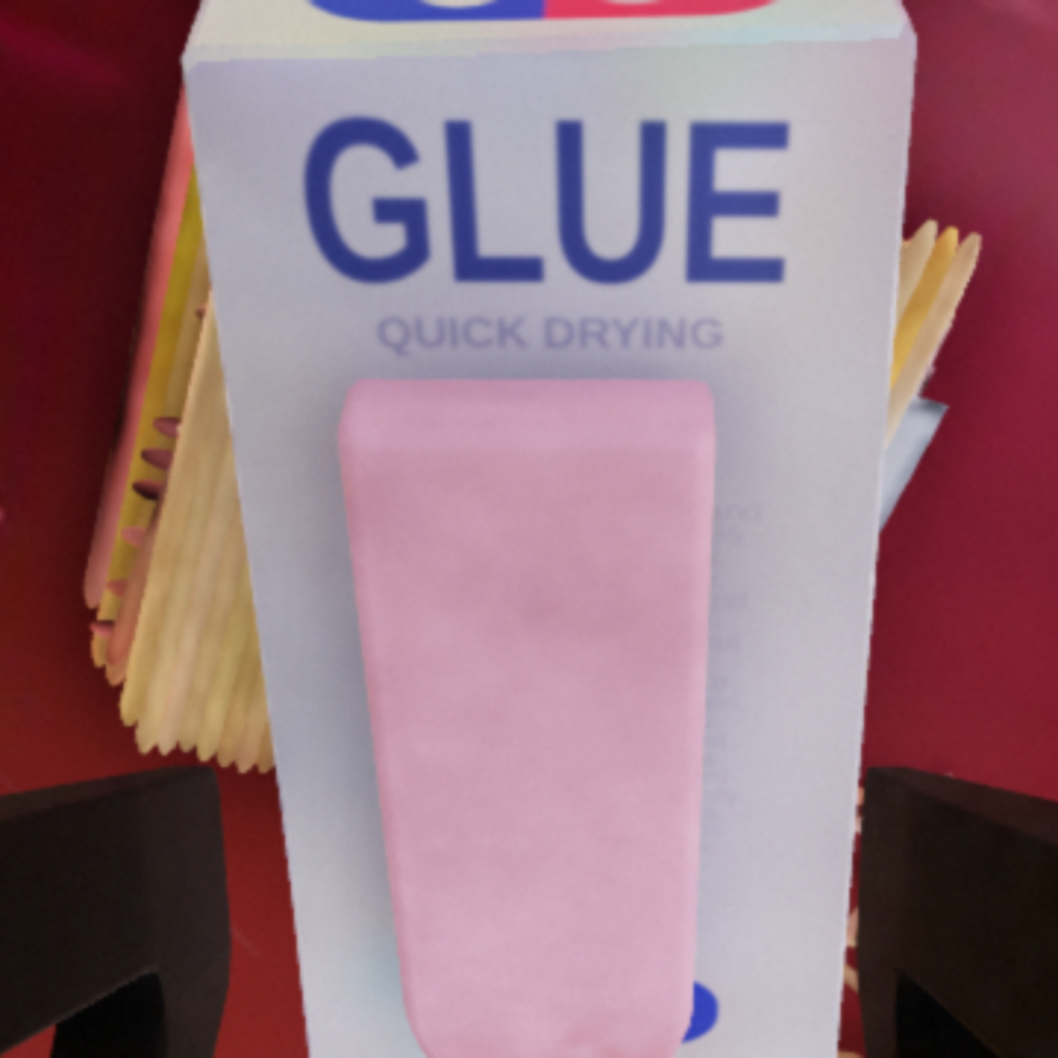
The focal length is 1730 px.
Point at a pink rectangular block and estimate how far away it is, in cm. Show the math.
Location: (518, 839)
Endpoints: (370, 718), (704, 718)
Size in pixels = 704 − 370 = 334 px
Real size ≈ 2.3 cm
Distance from the camera = focal length × real size ÷ size in pixels = 1730 × 2.3 ÷ 334 = 11.9 cm
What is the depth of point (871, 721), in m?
0.177
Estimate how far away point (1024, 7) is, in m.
0.132
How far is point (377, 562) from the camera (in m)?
0.112
